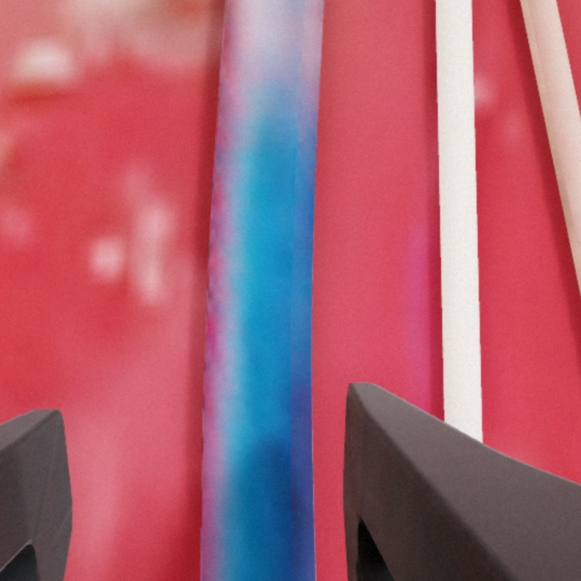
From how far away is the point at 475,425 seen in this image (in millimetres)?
117

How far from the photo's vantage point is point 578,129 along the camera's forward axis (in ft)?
0.400

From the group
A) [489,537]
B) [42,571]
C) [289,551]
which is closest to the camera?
[489,537]

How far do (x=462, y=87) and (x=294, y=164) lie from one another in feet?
0.080

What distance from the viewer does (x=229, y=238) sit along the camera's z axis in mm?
115

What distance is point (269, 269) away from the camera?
0.115 m

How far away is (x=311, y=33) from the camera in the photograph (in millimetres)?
119

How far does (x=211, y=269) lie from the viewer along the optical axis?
11.6 centimetres

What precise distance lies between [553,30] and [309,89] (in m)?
0.033

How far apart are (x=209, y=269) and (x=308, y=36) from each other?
0.032 m

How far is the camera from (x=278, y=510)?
0.368 feet

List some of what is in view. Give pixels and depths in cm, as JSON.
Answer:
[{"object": "long thin wooden stick", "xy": [451, 159], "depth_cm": 12.1}]

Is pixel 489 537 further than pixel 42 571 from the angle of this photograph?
No

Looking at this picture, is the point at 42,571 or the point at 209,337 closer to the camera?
the point at 42,571

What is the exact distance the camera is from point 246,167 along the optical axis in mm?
116

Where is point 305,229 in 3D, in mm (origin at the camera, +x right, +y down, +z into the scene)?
(2, -8, 117)

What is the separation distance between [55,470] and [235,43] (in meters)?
0.058

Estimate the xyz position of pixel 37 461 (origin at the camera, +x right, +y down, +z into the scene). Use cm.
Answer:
(-2.3, 1.5, 8.4)
